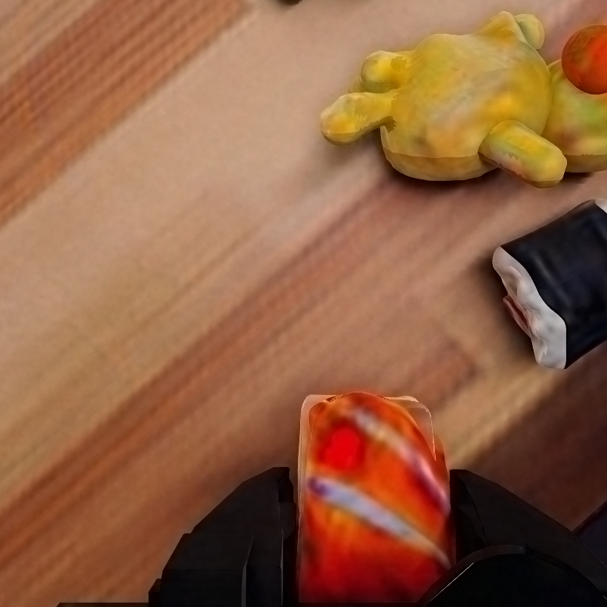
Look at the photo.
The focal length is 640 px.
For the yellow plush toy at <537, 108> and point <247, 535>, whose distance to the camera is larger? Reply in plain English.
Between the yellow plush toy at <537, 108> and point <247, 535>, the greater distance from the camera belongs to the yellow plush toy at <537, 108>.
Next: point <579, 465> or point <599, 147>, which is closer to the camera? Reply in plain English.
Of point <579, 465> and point <599, 147>, the shallower in depth is point <599, 147>.
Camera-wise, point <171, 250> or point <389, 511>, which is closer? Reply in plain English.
Of point <171, 250> and point <389, 511>, the camera is closer to point <389, 511>.
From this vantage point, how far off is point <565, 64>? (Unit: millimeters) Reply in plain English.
The range from the camera to point <565, 64> is 148 mm.
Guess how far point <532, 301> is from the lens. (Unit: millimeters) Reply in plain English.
Looking through the camera, point <532, 301> is about 146 mm away.
